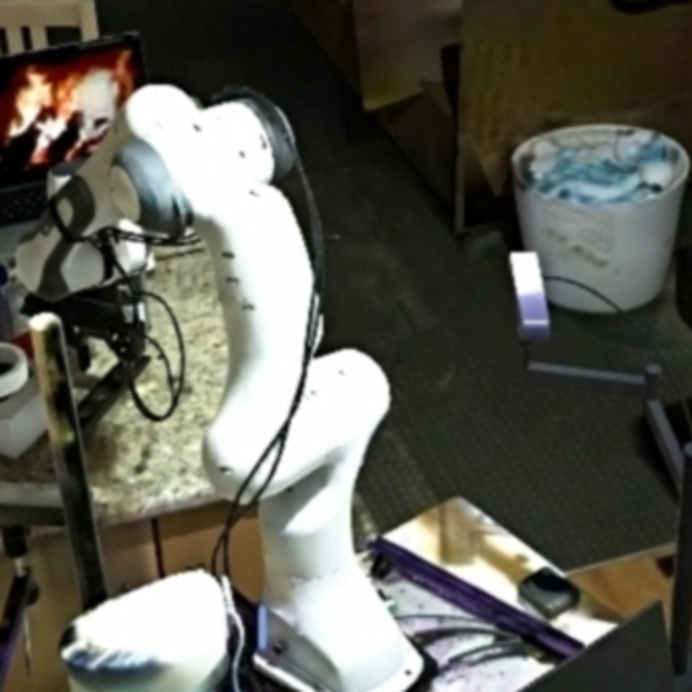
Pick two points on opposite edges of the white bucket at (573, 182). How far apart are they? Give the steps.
True size ≈ 39.6 cm
Opposite edges: (514, 195), (675, 228)
Size in the image = √((675 − 514)² + (228 − 195)²) = 164 px
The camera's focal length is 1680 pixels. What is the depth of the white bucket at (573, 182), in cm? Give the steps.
Depth = focal length × true size ÷ size in the image = 1680 × 39.6 ÷ 164 = 405.7 cm
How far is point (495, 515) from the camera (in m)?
3.519
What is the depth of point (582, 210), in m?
3.918
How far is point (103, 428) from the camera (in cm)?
241.6
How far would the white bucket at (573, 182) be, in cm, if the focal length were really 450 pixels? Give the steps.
Depth = focal length × true size ÷ size in the image = 450 × 39.6 ÷ 164 = 108.7 cm
